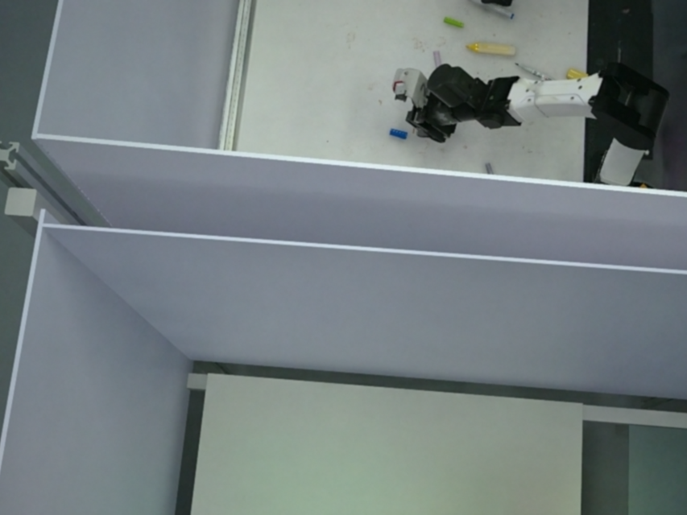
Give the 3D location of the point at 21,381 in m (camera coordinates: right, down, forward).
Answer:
(-0.335, 0.129, 1.012)

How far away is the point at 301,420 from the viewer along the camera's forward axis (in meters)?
1.84

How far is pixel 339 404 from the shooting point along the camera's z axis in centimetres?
184.6

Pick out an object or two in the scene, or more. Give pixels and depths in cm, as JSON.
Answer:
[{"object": "highlighter pen", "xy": [500, 48], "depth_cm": 202.9}]

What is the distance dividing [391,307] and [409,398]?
0.60 meters

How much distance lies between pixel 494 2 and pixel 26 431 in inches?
52.47

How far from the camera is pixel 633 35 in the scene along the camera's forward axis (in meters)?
2.04

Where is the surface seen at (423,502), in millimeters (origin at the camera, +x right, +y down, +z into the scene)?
(147, 453, 1794)

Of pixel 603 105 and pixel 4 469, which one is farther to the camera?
pixel 603 105

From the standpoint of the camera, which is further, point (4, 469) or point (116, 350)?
point (116, 350)

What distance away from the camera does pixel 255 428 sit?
1838mm

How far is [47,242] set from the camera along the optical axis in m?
1.06

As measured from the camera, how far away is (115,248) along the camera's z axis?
110.2 centimetres

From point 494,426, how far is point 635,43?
0.86 metres

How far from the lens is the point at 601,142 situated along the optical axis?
1.98 meters

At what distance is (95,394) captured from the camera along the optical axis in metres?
1.28

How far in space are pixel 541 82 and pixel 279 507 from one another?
896 millimetres

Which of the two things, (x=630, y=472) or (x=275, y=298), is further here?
(x=630, y=472)
